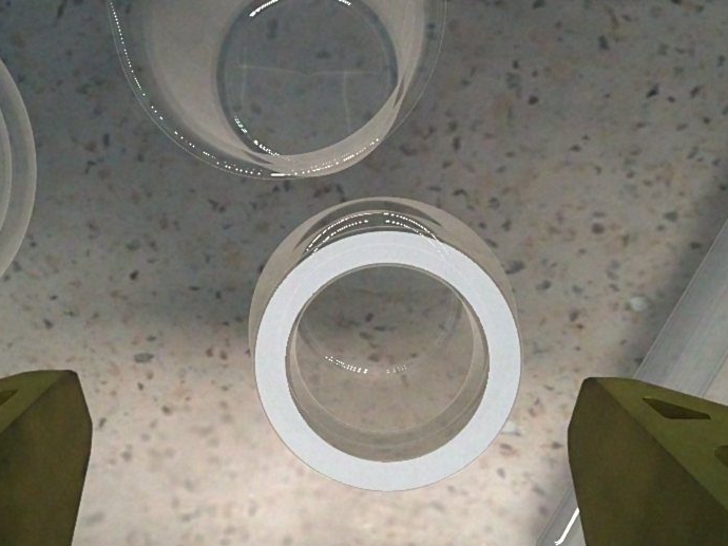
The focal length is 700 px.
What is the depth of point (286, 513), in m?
0.17
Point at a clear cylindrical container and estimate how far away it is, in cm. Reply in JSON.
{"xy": [365, 282], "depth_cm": 16.0}
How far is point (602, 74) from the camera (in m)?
0.16
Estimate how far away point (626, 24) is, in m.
0.15
